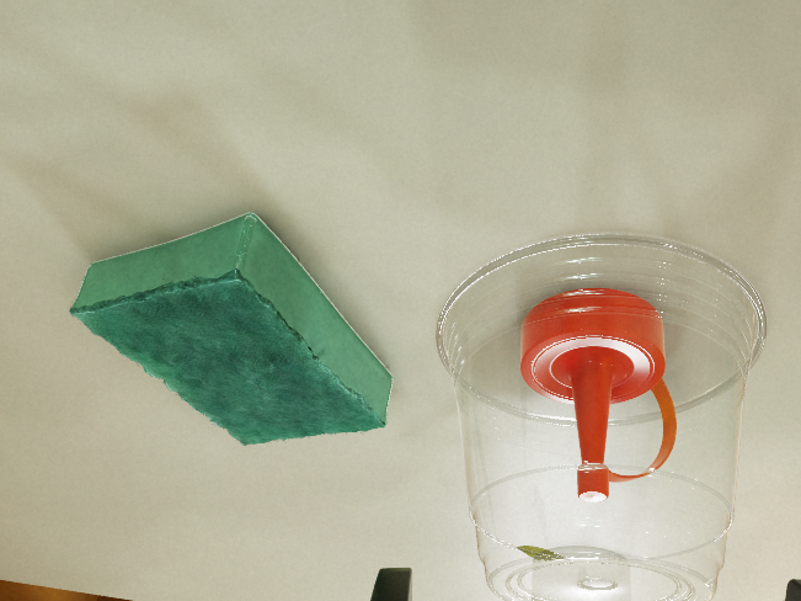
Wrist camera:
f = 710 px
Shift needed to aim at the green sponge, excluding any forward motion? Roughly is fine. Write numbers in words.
Nine centimetres to the left, five centimetres up.
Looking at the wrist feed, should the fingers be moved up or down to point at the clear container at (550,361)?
Up.
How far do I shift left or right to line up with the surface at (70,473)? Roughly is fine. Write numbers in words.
Twenty-two centimetres to the left.
